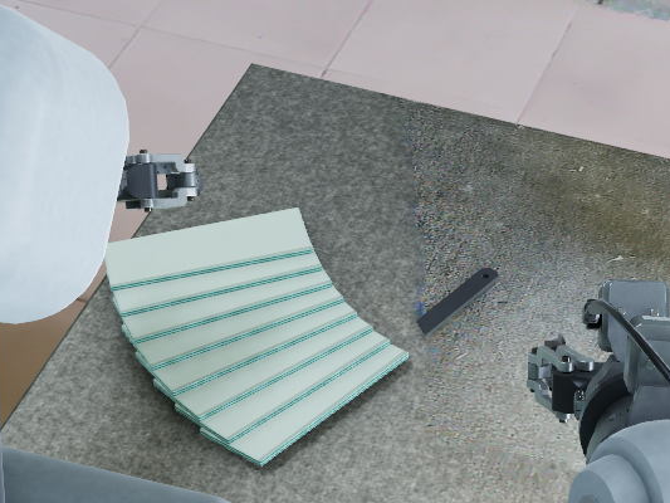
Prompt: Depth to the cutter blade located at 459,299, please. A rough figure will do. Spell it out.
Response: One hundred eighty-five centimetres.

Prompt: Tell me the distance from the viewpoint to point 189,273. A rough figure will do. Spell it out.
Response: One hundred eighty-five centimetres.

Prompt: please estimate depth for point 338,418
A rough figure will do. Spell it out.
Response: One hundred seventy-five centimetres.

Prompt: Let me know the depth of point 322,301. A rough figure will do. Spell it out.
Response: One hundred eighty-two centimetres.

